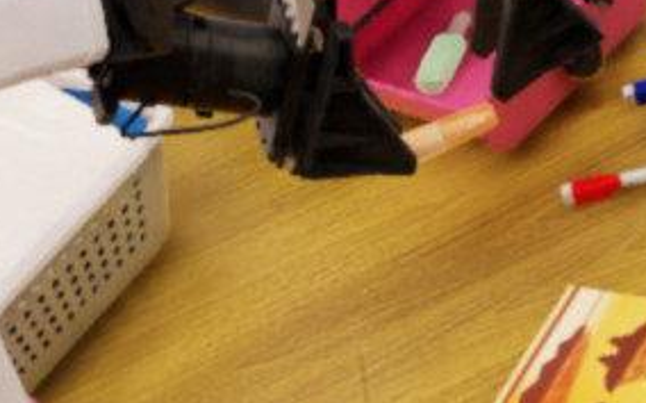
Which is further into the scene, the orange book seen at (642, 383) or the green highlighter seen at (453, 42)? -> The green highlighter
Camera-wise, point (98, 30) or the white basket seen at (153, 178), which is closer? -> Point (98, 30)
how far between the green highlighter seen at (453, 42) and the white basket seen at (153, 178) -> Around 0.24 m
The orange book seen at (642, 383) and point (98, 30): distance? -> Around 0.38 m
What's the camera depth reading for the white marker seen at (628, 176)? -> Around 1.64 m
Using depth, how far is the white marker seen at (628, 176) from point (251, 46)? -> Around 0.28 m
